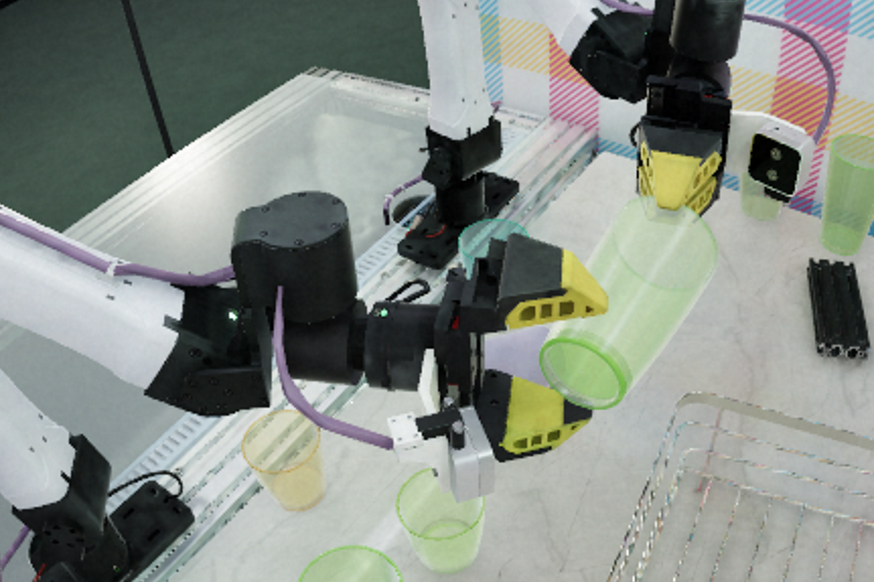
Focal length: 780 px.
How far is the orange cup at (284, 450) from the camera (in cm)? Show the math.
Actual size: about 9.9 cm
Edge pixels: (262, 416), (320, 502)
Apparent size = sqrt((320 - 262)^2 + (502 - 416)^2) = 104 px
Depth = focal length * actual size / apparent size = 780 * 9.9 / 104 = 74.2 cm
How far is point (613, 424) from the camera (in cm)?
75.8
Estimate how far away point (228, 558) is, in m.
0.674
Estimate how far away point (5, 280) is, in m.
0.411
